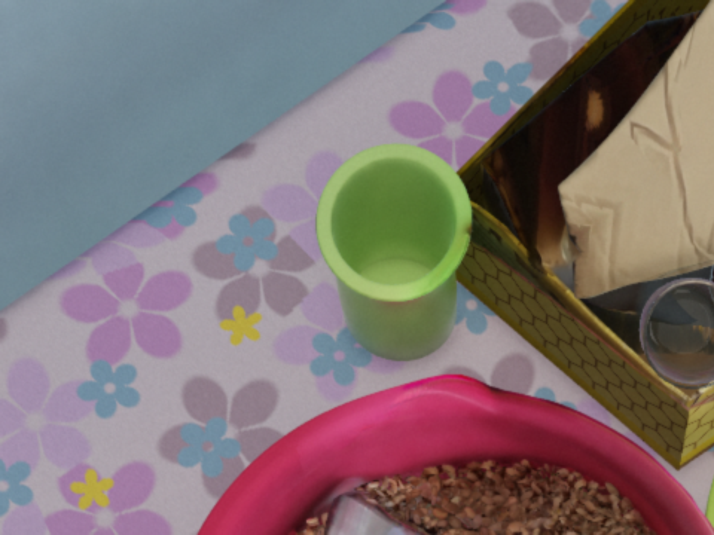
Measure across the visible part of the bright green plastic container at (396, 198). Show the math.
Actual size ≈ 11.2 cm
Edges: (316, 237), (460, 263)
Size in pixels = √((460 − 316)² + (263 − 237)²) = 146 px
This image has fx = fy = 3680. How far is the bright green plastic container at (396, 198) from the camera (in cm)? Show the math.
Depth = focal length × actual size / size in pixels = 3680 × 11.2 / 146 = 282.3 cm
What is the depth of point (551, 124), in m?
2.873
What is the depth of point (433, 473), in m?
2.816
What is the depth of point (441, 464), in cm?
281.6
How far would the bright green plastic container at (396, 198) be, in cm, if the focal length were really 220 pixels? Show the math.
Depth = focal length × actual size / size in pixels = 220 × 11.2 / 146 = 16.9 cm
